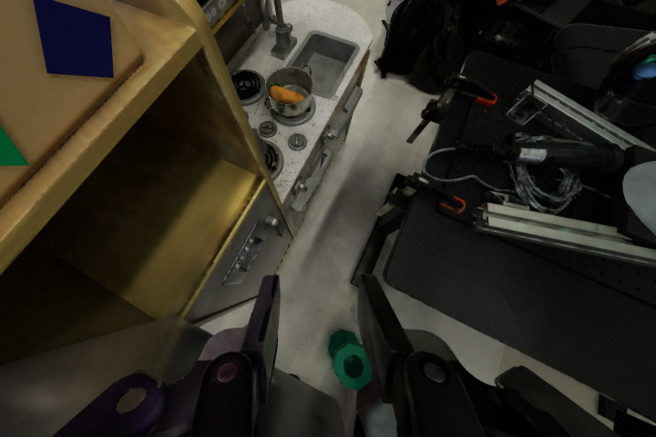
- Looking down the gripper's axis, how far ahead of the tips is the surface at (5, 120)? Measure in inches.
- about 0.6 in
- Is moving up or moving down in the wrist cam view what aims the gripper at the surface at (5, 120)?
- up
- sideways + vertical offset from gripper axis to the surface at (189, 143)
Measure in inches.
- left: 8.6 in; up: 2.3 in
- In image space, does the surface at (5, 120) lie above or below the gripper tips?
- above
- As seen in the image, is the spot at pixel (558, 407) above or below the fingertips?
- below
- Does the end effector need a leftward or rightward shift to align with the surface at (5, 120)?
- left
